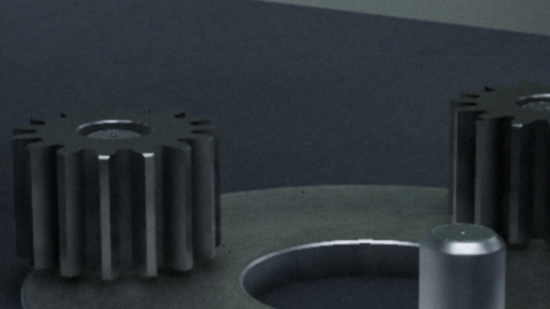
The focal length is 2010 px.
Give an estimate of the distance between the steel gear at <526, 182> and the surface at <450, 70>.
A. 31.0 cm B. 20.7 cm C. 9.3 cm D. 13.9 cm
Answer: B
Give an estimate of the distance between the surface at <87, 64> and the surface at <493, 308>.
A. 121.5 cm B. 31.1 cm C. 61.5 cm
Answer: B
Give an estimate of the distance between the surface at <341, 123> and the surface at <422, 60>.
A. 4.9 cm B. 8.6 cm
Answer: B
